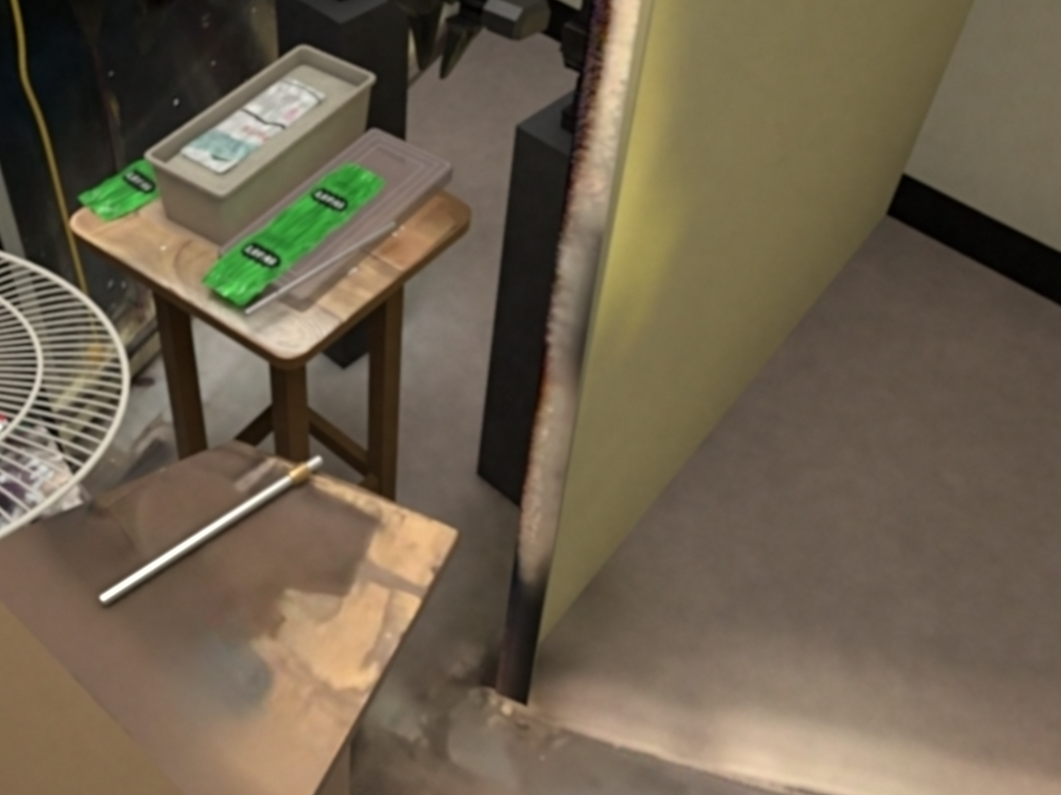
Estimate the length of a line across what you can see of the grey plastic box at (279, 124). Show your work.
Physical span ≈ 28.8 cm
Opposite edges: (164, 214), (355, 66)
Span in pixels = sqrt((355 - 164)^2 + (214 - 66)^2) = 242 px
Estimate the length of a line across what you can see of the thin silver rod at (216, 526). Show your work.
Physical span ≈ 18.8 cm
Opposite edges: (102, 603), (320, 458)
Span in pixels = sqrt((320 - 102)^2 + (603 - 458)^2) = 262 px
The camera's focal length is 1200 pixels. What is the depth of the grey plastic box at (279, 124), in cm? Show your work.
Distance from the camera = focal length * physical span / span in pixels = 1200 * 28.8 / 242 = 142.8 cm
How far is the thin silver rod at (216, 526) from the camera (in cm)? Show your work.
Distance from the camera = focal length * physical span / span in pixels = 1200 * 18.8 / 262 = 86.1 cm
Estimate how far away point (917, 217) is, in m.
2.484
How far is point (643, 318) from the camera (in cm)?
139.2
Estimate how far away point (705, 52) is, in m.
1.130
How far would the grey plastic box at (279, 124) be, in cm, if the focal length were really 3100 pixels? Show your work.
Distance from the camera = focal length * physical span / span in pixels = 3100 * 28.8 / 242 = 368.9 cm
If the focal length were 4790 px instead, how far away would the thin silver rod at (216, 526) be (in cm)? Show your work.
Distance from the camera = focal length * physical span / span in pixels = 4790 * 18.8 / 262 = 343.7 cm
